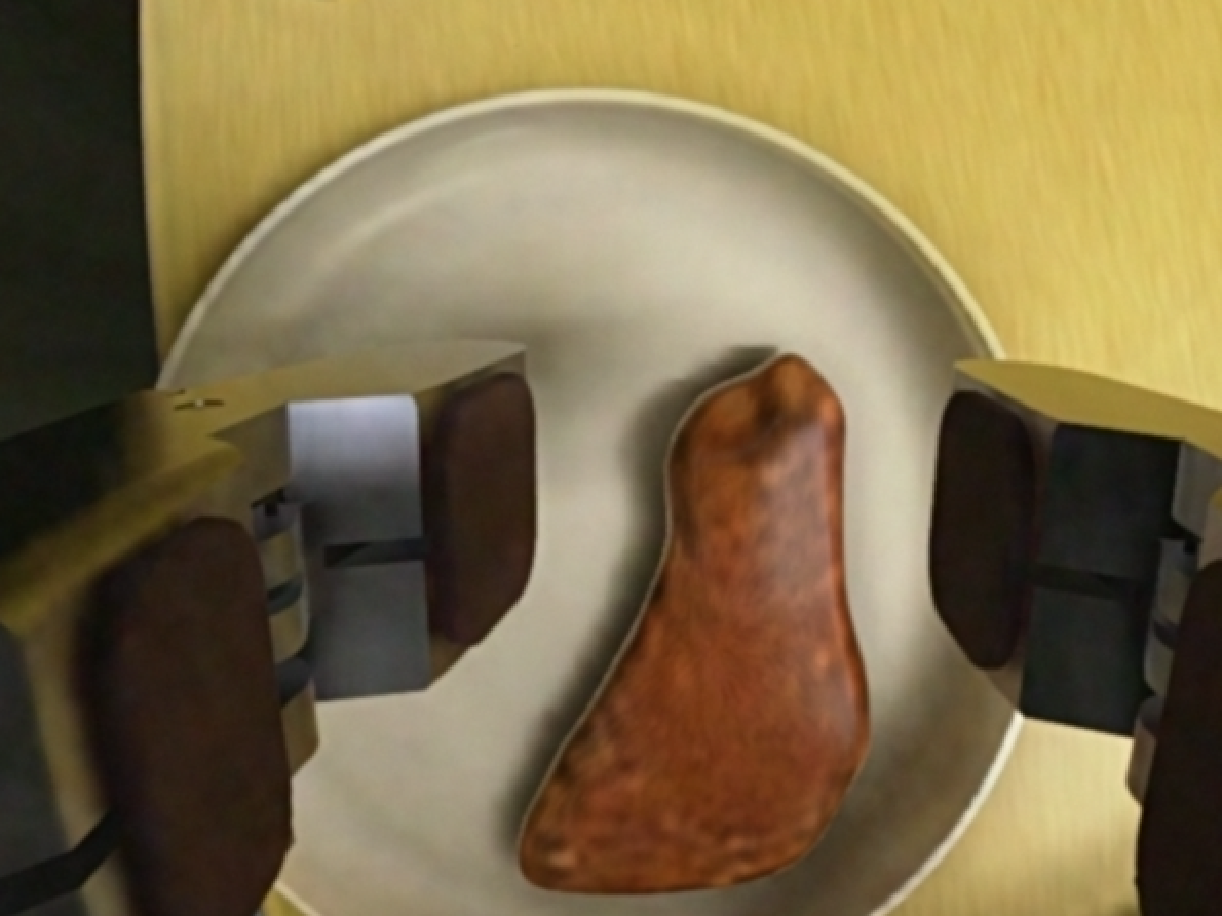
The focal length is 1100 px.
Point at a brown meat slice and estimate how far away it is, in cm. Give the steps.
Pixel: (682, 771)
Opposite edges: (653, 895), (843, 406)
Apparent span = √((843 - 653)² + (895 - 406)²) = 525 px
Actual span ≈ 12.4 cm
Depth = focal length × actual span / apparent span = 1100 × 12.4 / 525 = 26.0 cm
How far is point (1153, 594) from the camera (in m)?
0.10
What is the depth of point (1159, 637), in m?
0.10
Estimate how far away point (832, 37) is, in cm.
25.6
